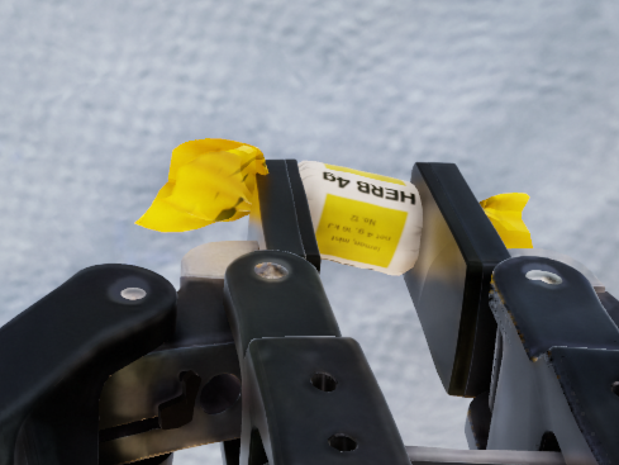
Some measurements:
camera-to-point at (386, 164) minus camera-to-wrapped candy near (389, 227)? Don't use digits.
sixty-five millimetres
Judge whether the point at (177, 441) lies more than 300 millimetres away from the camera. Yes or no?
no
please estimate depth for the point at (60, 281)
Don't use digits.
two hundred thirty-four millimetres
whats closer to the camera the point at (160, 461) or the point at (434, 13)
the point at (160, 461)
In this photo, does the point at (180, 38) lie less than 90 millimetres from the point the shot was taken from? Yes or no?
no
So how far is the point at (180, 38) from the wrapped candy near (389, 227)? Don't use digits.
seventy-four millimetres
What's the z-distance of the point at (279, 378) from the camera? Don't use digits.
ninety-nine millimetres
